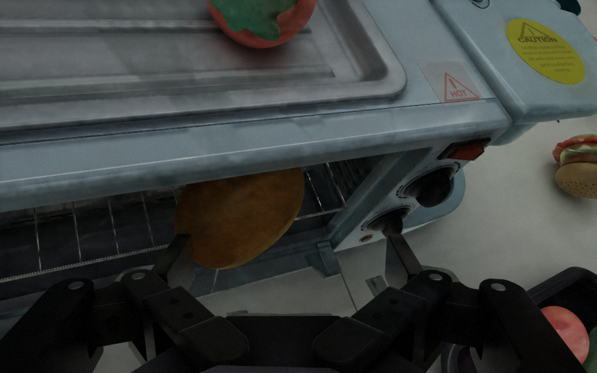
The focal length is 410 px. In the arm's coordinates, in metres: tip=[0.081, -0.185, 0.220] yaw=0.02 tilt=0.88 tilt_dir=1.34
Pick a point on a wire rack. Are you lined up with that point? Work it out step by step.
Wire rack: at (84, 262)
Going straight down, the gripper lands at: (244, 310)
Error right in the image ≈ -0.101 m
Error up in the image ≈ 0.005 m
Image right, in the arm's axes = (cos(yaw), sin(yaw)) = (cos(0.02), sin(0.02)) = (1.000, 0.020)
Image up, in the arm's axes = (-sin(yaw), cos(yaw)) = (-0.020, 1.000)
Move = error right × image right + error up × image up = -0.101 × (1.000, 0.020) + 0.005 × (-0.020, 1.000) = (-0.101, 0.003) m
Target = tip + move = (0.081, -0.185) + (-0.101, 0.003) = (-0.020, -0.182) m
Distance to move = √((-0.101)² + 0.003²) = 0.101 m
Lined up (within 0.02 m)? 0.101 ≥ 0.02, so no
